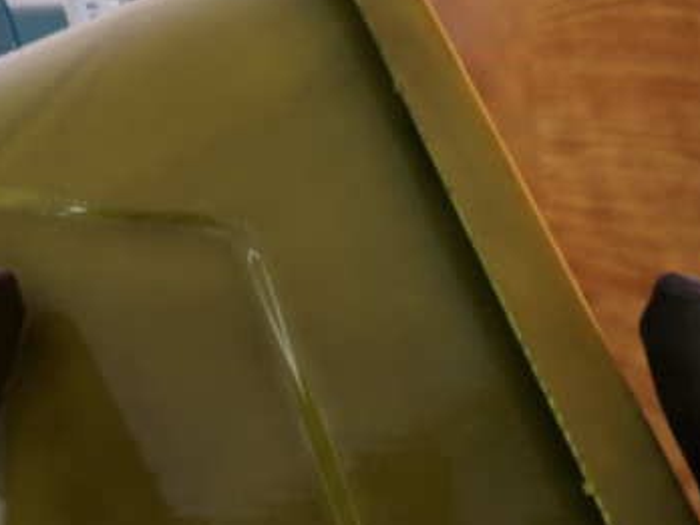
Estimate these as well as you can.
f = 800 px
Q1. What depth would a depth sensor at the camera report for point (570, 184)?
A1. 196 mm.

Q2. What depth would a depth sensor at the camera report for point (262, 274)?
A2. 114 mm.

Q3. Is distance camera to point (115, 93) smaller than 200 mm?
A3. Yes.

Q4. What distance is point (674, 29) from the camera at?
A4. 144 mm.

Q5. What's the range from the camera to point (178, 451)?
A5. 109 mm.

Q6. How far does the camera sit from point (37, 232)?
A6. 119 mm.

